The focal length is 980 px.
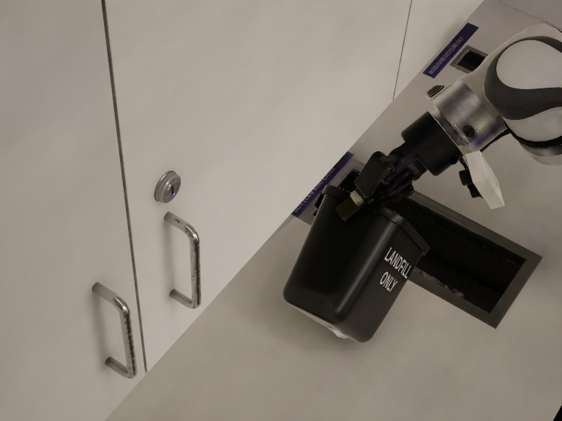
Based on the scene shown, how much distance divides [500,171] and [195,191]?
39.25 inches

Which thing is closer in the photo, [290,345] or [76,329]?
[76,329]

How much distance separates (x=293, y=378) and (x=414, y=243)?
0.841 feet

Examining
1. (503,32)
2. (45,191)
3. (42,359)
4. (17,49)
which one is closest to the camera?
(17,49)

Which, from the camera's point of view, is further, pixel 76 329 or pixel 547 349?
pixel 547 349

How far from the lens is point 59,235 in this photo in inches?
24.64

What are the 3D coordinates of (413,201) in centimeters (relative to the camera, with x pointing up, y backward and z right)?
(1.5, -161.3, 21.8)

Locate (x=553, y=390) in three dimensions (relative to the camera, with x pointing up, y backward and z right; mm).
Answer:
(-256, -1394, 387)

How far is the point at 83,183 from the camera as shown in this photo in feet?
2.036

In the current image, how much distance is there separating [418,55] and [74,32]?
626 mm

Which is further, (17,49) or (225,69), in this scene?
(225,69)

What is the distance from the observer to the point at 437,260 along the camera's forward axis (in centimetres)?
184.5

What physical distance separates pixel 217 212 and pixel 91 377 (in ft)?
0.559

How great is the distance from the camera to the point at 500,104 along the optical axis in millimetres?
1104

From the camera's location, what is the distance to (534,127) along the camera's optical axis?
1121 millimetres

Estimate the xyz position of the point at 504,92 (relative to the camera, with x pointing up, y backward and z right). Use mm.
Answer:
(132, -1095, 250)

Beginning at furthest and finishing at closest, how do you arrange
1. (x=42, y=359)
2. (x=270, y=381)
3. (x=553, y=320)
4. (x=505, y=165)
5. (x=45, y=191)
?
(x=505, y=165)
(x=553, y=320)
(x=270, y=381)
(x=42, y=359)
(x=45, y=191)

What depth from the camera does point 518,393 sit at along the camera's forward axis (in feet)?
4.555

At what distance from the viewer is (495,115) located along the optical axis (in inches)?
47.75

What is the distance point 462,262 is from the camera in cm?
181.7

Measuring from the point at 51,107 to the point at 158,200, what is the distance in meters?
0.174

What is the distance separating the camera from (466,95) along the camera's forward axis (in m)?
1.218

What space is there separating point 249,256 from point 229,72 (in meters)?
0.265
